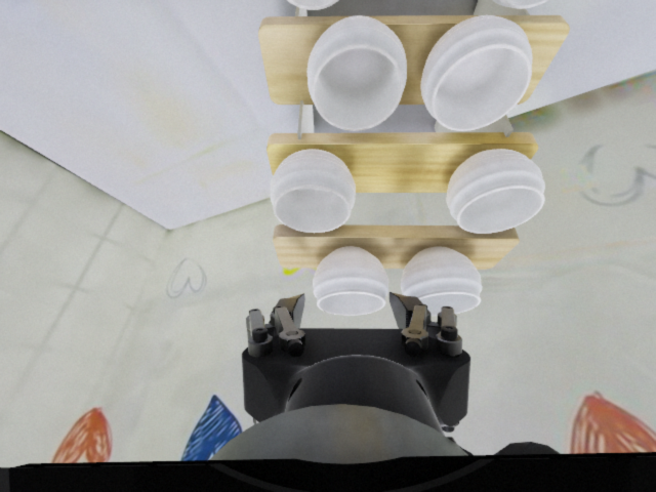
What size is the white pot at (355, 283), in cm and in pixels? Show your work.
True size: about 5.8 cm
Edge pixels: (312, 280), (388, 280)
Apparent size = 388 - 312 = 76 px
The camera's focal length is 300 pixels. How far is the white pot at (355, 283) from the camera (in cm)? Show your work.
Depth = focal length * true size / apparent size = 300 * 5.8 / 76 = 22.9 cm
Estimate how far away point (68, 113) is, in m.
0.35
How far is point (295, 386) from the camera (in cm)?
10.0
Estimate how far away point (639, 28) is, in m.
0.28
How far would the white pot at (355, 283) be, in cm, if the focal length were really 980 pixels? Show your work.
Depth = focal length * true size / apparent size = 980 * 5.8 / 76 = 74.8 cm
